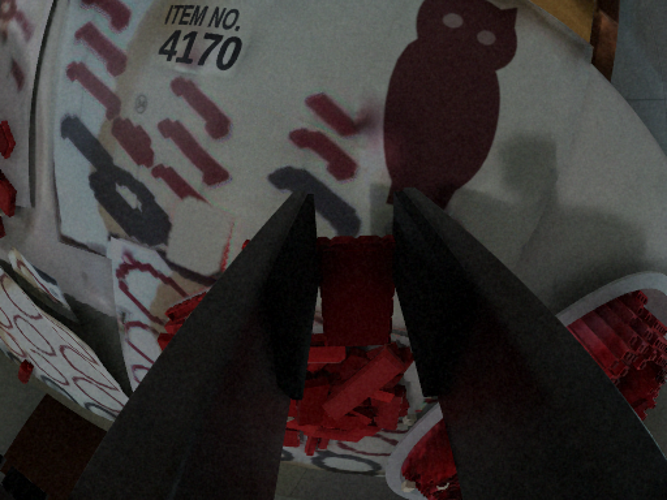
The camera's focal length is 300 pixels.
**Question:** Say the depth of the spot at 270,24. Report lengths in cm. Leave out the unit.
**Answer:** 10.1

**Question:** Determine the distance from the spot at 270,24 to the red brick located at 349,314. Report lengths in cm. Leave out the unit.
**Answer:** 12.4

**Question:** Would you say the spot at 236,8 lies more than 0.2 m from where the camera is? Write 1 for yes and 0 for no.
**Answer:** 0

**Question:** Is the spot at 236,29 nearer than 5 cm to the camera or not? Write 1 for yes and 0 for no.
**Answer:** 0

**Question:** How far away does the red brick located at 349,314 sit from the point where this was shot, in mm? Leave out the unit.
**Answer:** 95

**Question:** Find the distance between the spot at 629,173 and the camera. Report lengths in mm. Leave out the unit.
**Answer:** 124

